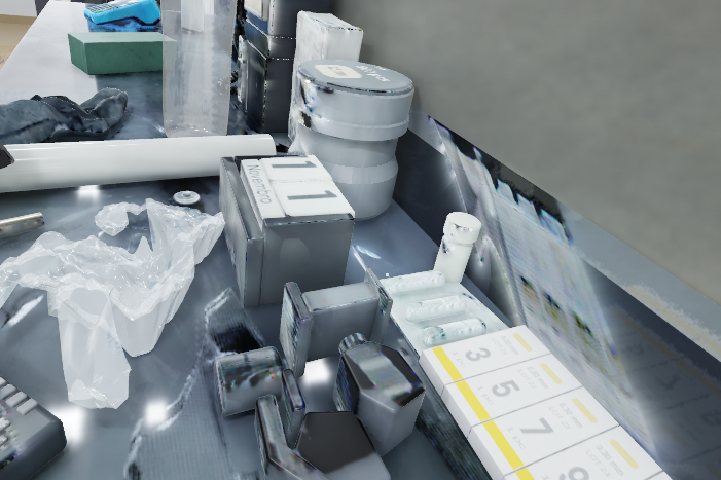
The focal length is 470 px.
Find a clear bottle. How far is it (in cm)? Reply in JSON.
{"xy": [185, 45], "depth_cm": 51.4}
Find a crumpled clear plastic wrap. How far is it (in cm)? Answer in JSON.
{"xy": [105, 316], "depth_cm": 24.9}
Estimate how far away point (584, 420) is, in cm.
28.8
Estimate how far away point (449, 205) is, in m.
0.44
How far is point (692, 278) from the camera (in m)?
0.25
